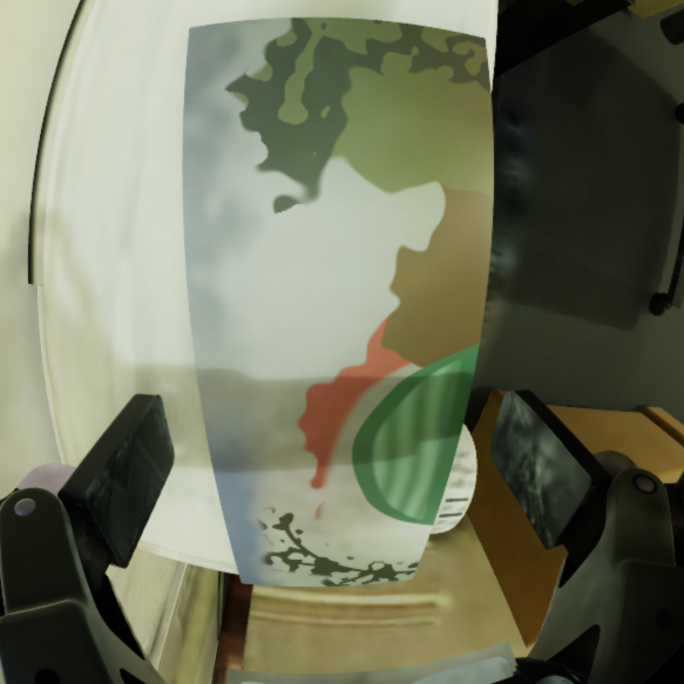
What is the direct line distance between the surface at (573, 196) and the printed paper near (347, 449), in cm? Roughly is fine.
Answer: 89 centimetres
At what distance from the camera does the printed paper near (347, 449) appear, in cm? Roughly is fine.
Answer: 10 centimetres
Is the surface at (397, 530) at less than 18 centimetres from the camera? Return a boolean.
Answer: True
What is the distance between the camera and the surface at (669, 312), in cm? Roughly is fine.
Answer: 84 centimetres
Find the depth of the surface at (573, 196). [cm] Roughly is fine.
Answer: 67 centimetres
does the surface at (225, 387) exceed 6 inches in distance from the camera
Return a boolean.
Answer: False
